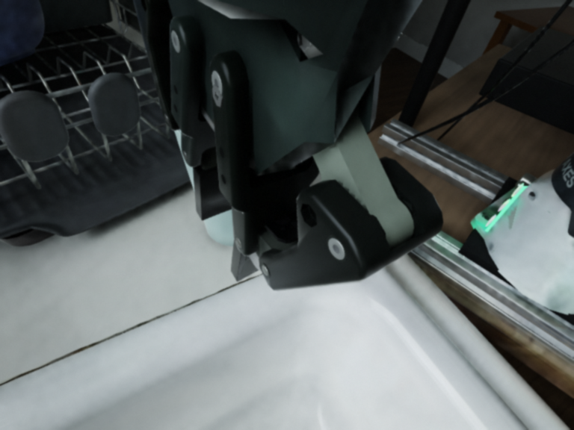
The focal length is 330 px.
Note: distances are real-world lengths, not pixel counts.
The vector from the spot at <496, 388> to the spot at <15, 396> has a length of 34.3cm.
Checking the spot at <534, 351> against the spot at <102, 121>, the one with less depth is the spot at <102, 121>.
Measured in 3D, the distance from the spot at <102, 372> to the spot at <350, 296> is 19.5cm.
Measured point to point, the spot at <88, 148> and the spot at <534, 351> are 55.3cm apart.
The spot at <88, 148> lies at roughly 36.4cm from the camera.
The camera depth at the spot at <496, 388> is 26.3cm.
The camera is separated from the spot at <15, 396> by 20.6cm.
